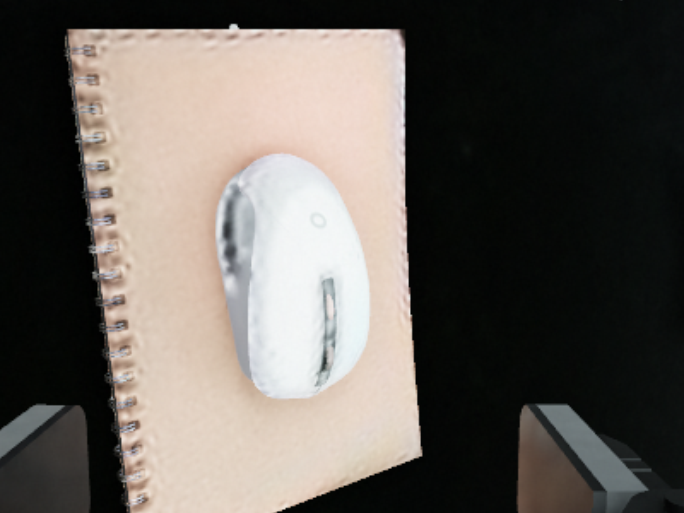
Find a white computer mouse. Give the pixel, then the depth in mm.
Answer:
[318,322], 301 mm

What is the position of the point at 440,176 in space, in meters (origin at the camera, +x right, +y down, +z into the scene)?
(0.050, -0.040, 0.388)

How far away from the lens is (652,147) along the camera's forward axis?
485 mm

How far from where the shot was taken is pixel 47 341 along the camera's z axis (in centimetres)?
28.7

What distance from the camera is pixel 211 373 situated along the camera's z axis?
317mm

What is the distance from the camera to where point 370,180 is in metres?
0.354

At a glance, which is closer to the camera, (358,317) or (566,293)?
(358,317)

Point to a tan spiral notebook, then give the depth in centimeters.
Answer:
[221,94], 30.8 centimeters

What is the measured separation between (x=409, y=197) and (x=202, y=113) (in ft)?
0.388

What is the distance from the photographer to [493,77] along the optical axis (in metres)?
0.403

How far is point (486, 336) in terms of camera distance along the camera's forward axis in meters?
0.418

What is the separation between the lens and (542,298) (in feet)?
1.446

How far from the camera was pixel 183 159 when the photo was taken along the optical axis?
0.990ft

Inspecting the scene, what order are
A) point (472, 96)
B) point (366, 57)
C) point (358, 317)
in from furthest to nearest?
1. point (472, 96)
2. point (366, 57)
3. point (358, 317)

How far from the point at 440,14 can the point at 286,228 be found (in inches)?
6.02

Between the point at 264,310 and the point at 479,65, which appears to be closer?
the point at 264,310

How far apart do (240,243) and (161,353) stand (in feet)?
0.176

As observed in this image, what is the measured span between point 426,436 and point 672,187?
244mm

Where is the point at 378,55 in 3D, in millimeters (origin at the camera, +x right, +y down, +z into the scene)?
(17, -91, 350)
